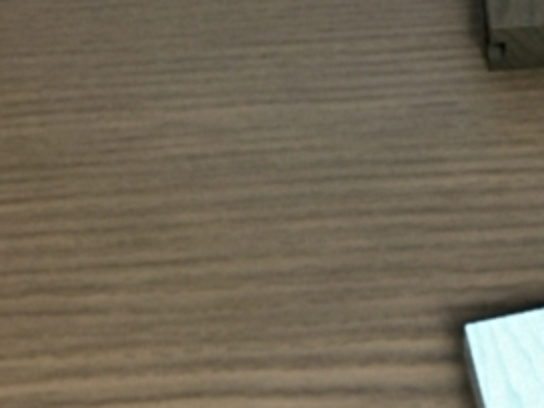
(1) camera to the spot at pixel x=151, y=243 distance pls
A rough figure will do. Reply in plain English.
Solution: 26 cm.
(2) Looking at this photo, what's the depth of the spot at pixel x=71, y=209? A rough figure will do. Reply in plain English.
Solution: I'd estimate 27 cm.
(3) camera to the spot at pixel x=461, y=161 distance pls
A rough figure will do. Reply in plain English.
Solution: About 25 cm from the camera.
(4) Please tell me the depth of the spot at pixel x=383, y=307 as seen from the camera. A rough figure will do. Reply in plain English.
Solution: Approximately 24 cm.
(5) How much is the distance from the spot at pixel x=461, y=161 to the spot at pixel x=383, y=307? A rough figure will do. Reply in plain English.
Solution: 5 cm
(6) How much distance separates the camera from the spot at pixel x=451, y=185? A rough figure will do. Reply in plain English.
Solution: Approximately 25 cm.
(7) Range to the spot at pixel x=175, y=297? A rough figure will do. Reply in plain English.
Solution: I'd say 25 cm.
